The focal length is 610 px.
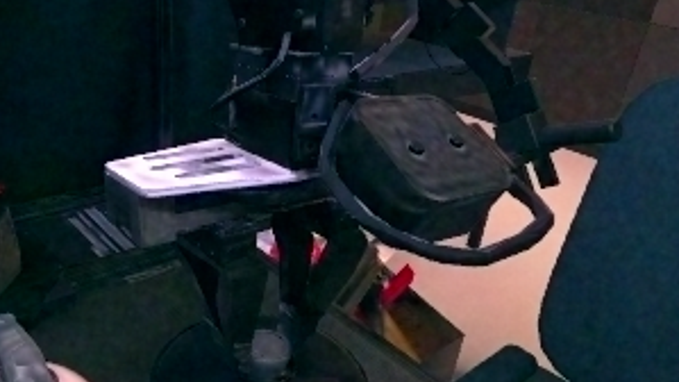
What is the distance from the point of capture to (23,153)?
766 mm

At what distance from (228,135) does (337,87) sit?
0.04 m

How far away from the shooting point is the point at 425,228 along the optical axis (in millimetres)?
198

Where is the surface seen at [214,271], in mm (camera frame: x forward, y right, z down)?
(292, -61, 39)

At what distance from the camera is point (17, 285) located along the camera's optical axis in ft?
1.86

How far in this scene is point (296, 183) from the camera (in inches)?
10.20

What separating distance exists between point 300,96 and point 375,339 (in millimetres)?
427

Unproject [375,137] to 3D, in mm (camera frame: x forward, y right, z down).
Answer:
(197, 11, -16)

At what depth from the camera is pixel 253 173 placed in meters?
0.24

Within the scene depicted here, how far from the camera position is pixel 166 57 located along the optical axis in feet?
2.59

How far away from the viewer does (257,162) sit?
261mm

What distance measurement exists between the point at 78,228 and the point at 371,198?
2.068 feet

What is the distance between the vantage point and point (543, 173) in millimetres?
756

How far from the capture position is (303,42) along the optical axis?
0.801 feet

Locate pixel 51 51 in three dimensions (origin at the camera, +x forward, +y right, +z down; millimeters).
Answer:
(714, -347, -167)
